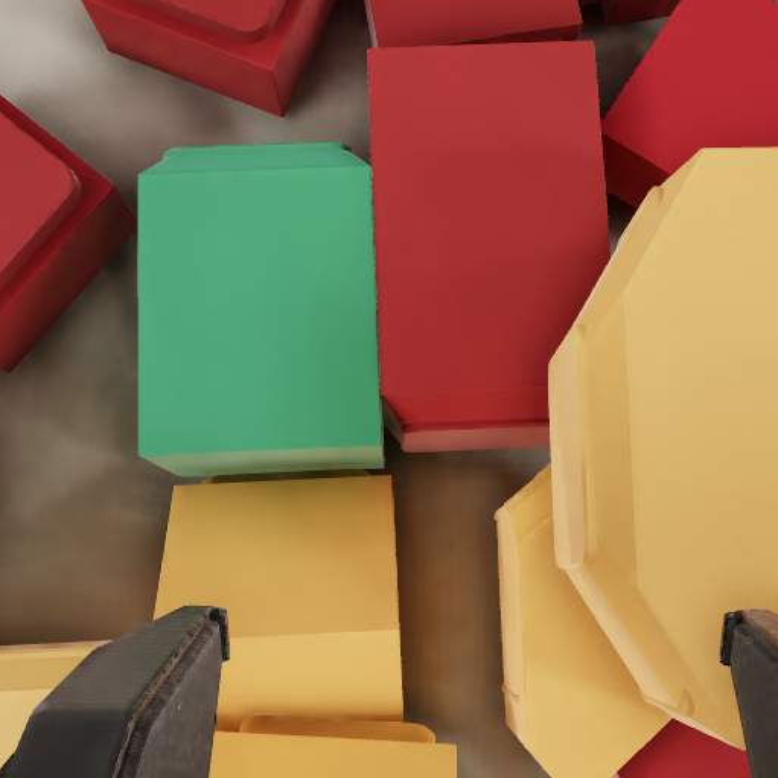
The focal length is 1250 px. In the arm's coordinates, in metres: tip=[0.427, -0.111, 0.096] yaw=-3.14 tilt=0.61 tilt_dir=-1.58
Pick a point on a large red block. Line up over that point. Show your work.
Large red block: pixel (466, 335)
Where the gripper would land: (442, 604)
Error right in the picture ≈ 0.003 m
Error up in the picture ≈ 0.035 m
Picture right, in the arm's axes = (cos(yaw), sin(yaw)) = (cos(-3.14), sin(-3.14)) = (-1.000, -0.002)
Picture up, in the arm's axes = (-sin(yaw), cos(yaw)) = (0.002, -1.000)
Move = error right × picture right + error up × picture up = 0.003 × (-1.000, -0.002) + 0.035 × (0.002, -1.000) = (-0.003, -0.035) m
Target = tip + move = (0.427, -0.111) + (-0.003, -0.035) = (0.424, -0.146) m
Distance to move = √((-0.003)² + (-0.035)²) = 0.035 m
Lined up before the move (within 0.02 m)? 0.035 ≥ 0.02, so no
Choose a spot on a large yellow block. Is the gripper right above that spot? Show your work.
Large yellow block: pixel (736, 477)
Where the gripper would land: (442, 604)
Error right in the picture ≈ 0.029 m
Error up in the picture ≈ 0.014 m
Picture right, in the arm's axes = (cos(yaw), sin(yaw)) = (cos(-3.14), sin(-3.14)) = (-1.000, -0.002)
Picture up, in the arm's axes = (-sin(yaw), cos(yaw)) = (0.002, -1.000)
Move = error right × picture right + error up × picture up = 0.029 × (-1.000, -0.002) + 0.014 × (0.002, -1.000) = (-0.029, -0.014) m
Target = tip + move = (0.427, -0.111) + (-0.029, -0.014) = (0.398, -0.125) m
Distance to move = √((-0.029)² + (-0.014)²) = 0.032 m
Lined up (within 0.02 m)? 0.032 ≥ 0.02, so no
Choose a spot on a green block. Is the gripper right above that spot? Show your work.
Green block: pixel (241, 328)
Where the gripper would land: (442, 604)
Error right in the picture ≈ -0.027 m
Error up in the picture ≈ 0.036 m
Picture right, in the arm's axes = (cos(yaw), sin(yaw)) = (cos(-3.14), sin(-3.14)) = (-1.000, -0.002)
Picture up, in the arm's axes = (-sin(yaw), cos(yaw)) = (0.002, -1.000)
Move = error right × picture right + error up × picture up = -0.027 × (-1.000, -0.002) + 0.036 × (0.002, -1.000) = (0.027, -0.036) m
Target = tip + move = (0.427, -0.111) + (0.027, -0.036) = (0.454, -0.147) m
Distance to move = √(0.027² + (-0.036)²) = 0.045 m
Lined up (within 0.02 m)? 0.045 ≥ 0.02, so no
